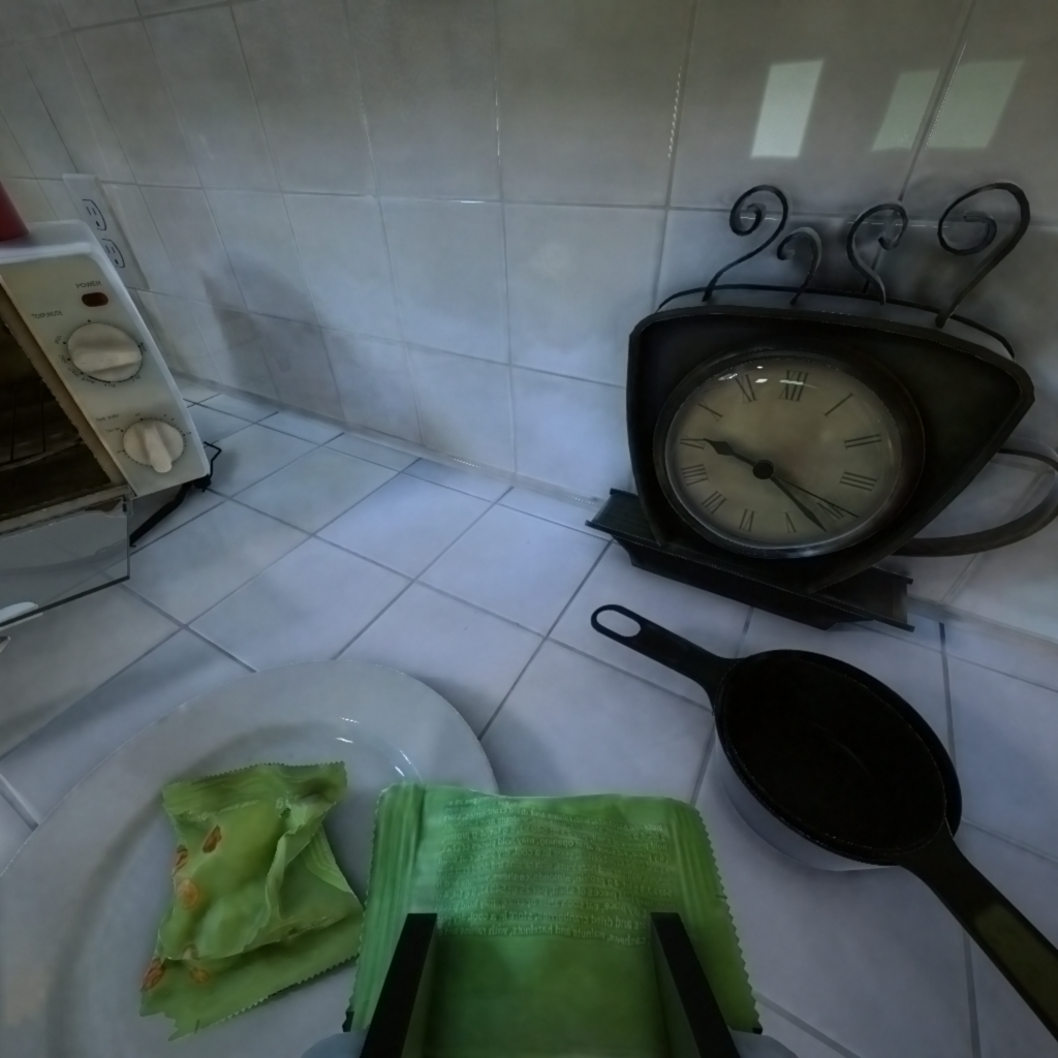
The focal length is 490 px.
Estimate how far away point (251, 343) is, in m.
0.56
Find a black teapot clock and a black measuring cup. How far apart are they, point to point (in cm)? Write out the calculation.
Black teapot clock: pixel (840, 401), depth ≈ 24.3 cm
Black measuring cup: pixel (709, 671), depth ≈ 25.0 cm
Difference across the image ≈ 14.9 cm
Depth difference = 25.0 − 24.3 = 0.7 cm
Distance = √(difference across the image² + depth difference²) = √(14.9² + 0.7²) = 14.9 cm
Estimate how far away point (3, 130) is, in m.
0.57
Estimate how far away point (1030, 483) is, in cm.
27.0
